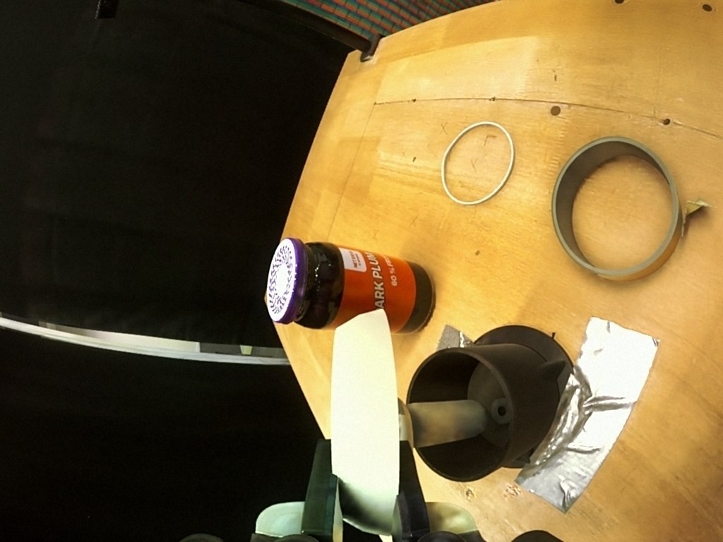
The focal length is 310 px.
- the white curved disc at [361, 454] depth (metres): 0.07
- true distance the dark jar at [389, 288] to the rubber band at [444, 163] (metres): 0.14
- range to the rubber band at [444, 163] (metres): 0.28
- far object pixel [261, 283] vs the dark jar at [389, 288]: pixel [261, 283]
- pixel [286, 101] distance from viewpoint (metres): 0.59
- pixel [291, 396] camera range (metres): 0.78
